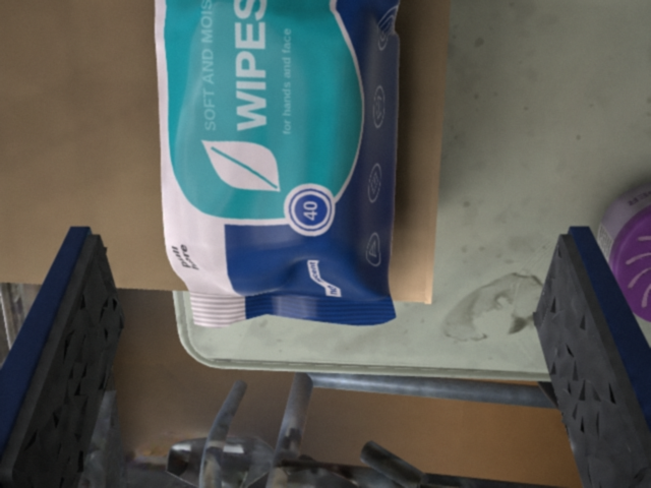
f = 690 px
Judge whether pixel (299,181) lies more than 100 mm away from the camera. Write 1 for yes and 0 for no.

1

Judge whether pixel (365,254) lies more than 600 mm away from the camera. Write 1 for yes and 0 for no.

0

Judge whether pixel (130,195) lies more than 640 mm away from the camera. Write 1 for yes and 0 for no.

0

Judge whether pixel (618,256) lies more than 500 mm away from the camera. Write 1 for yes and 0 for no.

0

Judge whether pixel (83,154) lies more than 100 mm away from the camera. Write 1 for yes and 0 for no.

1

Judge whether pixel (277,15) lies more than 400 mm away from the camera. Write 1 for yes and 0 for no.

0

